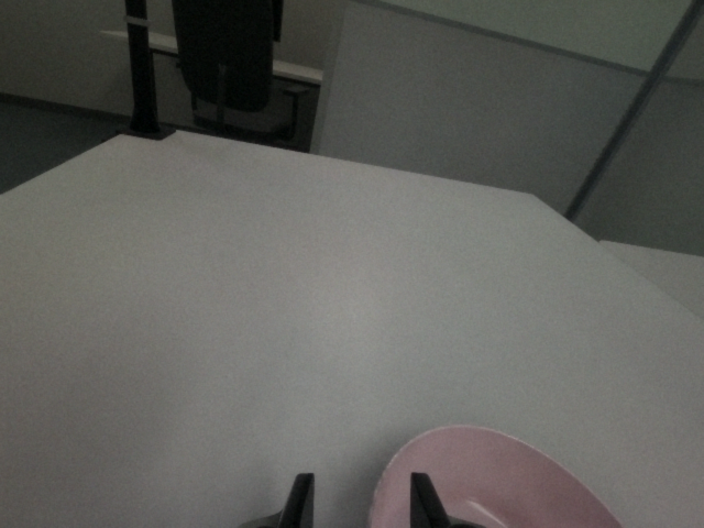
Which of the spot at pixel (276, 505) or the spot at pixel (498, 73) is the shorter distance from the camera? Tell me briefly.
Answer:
I'd say the spot at pixel (276, 505).
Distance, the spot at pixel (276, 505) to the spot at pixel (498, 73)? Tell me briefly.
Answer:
Best guess: 1254 millimetres.
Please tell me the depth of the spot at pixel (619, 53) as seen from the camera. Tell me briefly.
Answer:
Roughly 1076 millimetres from the viewpoint.
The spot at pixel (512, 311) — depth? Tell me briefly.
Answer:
Roughly 364 millimetres from the viewpoint.
